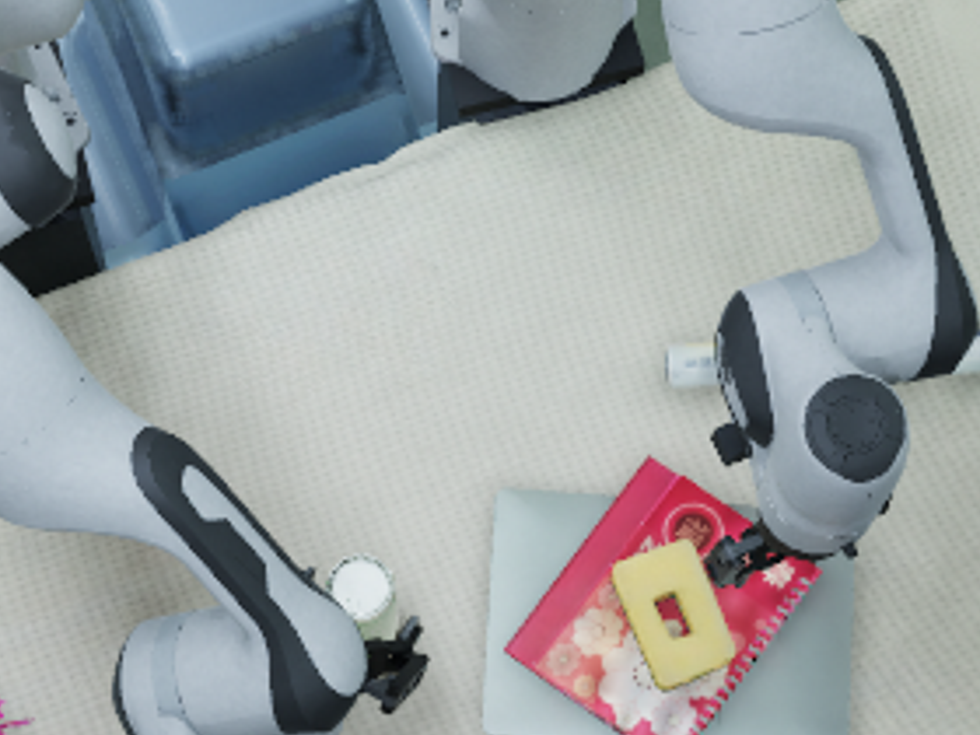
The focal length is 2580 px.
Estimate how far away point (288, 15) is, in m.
2.29
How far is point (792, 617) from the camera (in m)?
2.17
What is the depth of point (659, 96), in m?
2.30
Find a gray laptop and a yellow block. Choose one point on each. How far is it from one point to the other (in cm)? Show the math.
Gray laptop: at (516, 575), depth: about 217.2 cm
Yellow block: at (698, 652), depth: about 211.6 cm
Difference across the image: about 16.0 cm
Depth difference = 217.2 - 211.6 = 5.6 cm
Straight-line distance = sqrt(difference across the image^2 + depth difference^2) = sqrt(16.0^2 + 5.6^2) = 17.0 cm
